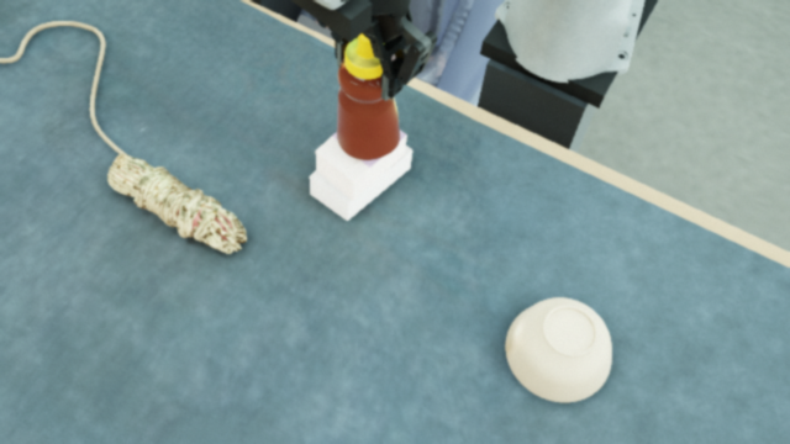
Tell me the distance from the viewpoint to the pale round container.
Approx. 850 mm
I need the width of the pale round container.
Approx. 108 mm
